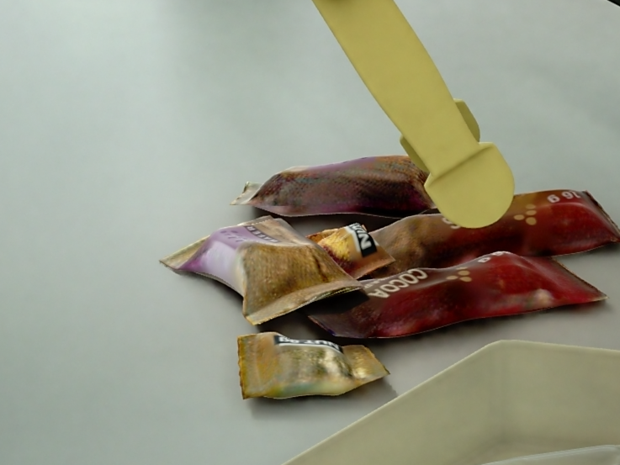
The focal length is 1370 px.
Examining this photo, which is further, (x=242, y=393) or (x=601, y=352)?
(x=242, y=393)

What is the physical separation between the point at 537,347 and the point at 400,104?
0.08 metres

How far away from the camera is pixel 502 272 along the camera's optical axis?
44.2 cm

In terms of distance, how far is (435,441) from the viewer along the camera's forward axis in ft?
1.15

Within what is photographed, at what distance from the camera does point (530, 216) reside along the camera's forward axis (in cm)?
48.1

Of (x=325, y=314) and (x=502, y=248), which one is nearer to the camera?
(x=325, y=314)

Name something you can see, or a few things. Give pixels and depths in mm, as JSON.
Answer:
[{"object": "gold wrapped candy", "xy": [297, 365], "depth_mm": 396}]

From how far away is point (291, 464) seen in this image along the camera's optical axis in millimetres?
315

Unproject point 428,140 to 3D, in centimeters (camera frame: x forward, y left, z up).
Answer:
(34.1, -2.9, 2.3)

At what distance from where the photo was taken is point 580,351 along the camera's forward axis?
0.36 metres

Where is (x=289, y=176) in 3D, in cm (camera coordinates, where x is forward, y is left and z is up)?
(50.2, 0.7, 2.1)

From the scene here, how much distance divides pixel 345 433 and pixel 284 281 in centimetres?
11.4

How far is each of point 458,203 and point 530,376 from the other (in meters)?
0.05

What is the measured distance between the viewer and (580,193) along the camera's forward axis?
504 millimetres

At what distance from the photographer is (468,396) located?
0.36 meters

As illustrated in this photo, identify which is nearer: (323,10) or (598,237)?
(323,10)

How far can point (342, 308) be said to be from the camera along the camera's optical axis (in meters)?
0.43
